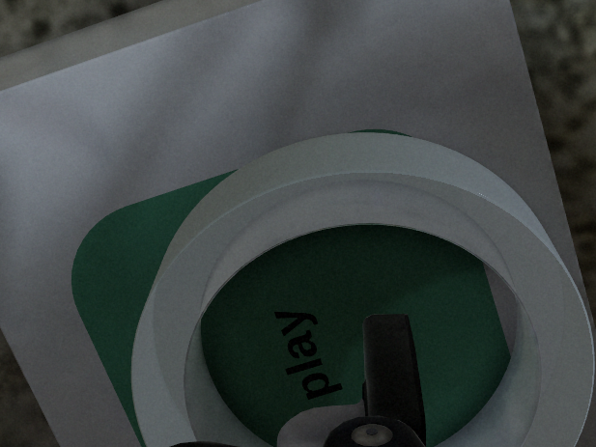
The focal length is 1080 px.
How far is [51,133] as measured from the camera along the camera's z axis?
242 millimetres

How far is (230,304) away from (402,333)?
0.333ft

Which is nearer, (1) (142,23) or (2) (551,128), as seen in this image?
(1) (142,23)

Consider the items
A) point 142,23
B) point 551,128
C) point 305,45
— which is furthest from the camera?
point 551,128

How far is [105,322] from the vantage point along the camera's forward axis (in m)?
0.257

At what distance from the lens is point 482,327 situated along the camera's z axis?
257mm

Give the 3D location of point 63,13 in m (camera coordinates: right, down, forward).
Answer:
(-0.064, -0.057, 0.300)

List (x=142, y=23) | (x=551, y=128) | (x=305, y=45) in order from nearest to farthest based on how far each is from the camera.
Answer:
1. (x=305, y=45)
2. (x=142, y=23)
3. (x=551, y=128)

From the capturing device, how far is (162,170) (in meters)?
0.244

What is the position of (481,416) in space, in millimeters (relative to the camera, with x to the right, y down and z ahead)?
(45, 47, 262)

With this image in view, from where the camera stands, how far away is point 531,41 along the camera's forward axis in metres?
0.301

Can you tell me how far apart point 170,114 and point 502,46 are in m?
0.074

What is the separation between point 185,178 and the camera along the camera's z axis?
0.804 feet

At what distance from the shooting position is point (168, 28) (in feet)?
0.786

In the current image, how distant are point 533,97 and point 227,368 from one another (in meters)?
0.096

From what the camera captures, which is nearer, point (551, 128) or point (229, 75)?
point (229, 75)

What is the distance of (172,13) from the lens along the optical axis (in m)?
0.261

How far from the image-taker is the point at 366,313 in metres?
0.256

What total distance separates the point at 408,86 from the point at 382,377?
10.6 cm

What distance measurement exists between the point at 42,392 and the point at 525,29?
0.162 meters

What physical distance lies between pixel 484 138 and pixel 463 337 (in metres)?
0.049

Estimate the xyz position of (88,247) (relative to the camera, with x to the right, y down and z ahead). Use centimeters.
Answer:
(-4.8, 0.6, 25.1)
